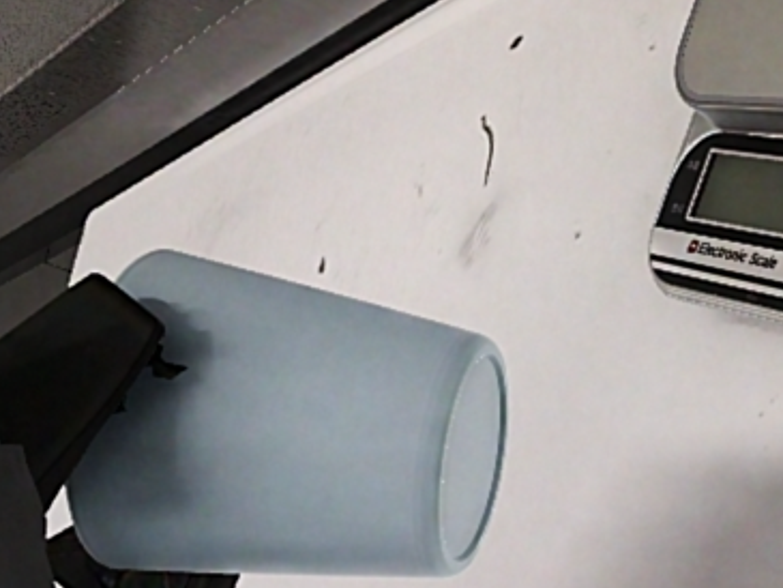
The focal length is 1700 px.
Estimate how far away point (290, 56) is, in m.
0.845
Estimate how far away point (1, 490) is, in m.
0.125
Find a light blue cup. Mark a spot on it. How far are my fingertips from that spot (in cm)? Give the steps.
Where the fingertips would meet: pixel (682, 453), depth ~ 13.2 cm
Light blue cup: pixel (387, 413), depth ~ 35.9 cm
Ahead = object depth - fingertip depth = 35.9 - 13.2 = 22.7 cm
Right of the fingertips ~ -5.3 cm
Down from the fingertips ~ 0.4 cm
Straight-line distance = sqrt(ahead**2 + right**2 + down**2) = sqrt(22.7**2 + (-5.3)**2 + 0.4**2) = 23.3 cm
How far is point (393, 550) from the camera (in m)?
0.367
